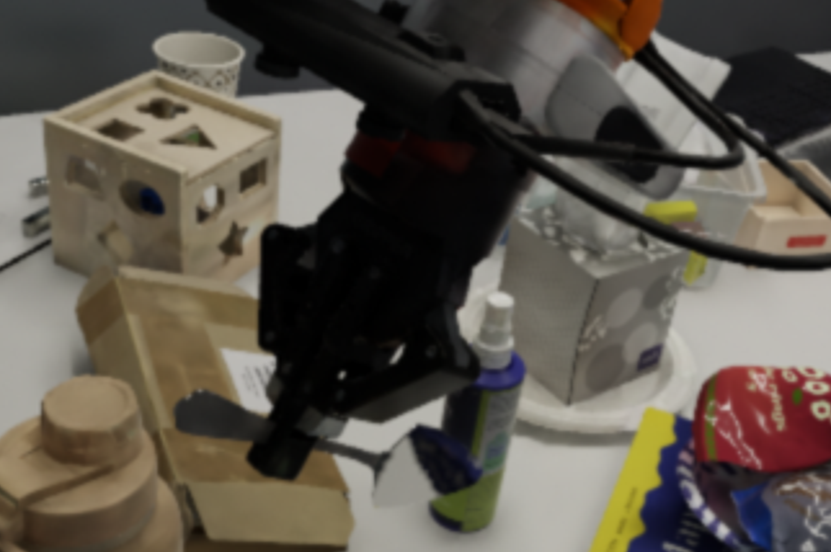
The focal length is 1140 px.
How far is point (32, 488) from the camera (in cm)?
46.8
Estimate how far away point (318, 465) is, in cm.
78.2
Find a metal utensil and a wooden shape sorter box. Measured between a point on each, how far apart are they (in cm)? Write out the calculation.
Metal utensil: pixel (409, 483), depth ≈ 56.8 cm
Wooden shape sorter box: pixel (197, 236), depth ≈ 95.7 cm
Gap across the image ≈ 27.2 cm
Depth gap = 95.7 - 56.8 = 38.9 cm
Distance = √(gap across the image² + depth gap²) = √(27.2² + 38.9²) = 47.5 cm
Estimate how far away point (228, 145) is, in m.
0.976
